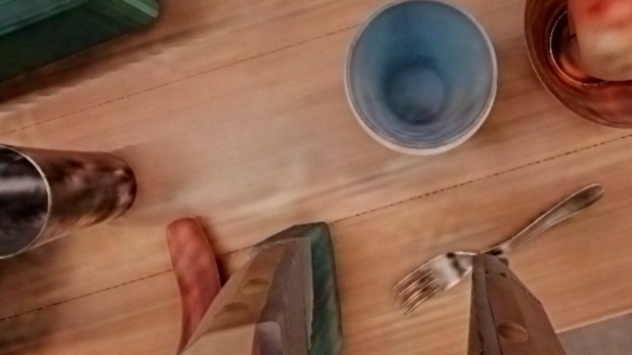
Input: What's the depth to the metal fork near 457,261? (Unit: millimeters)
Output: 269 mm
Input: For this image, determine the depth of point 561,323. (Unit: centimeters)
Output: 25.3 cm
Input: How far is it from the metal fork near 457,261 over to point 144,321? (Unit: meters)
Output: 0.274 m
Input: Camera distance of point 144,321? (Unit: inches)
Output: 13.7 in
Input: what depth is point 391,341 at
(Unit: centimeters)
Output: 29.2 cm
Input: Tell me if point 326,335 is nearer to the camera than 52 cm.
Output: yes
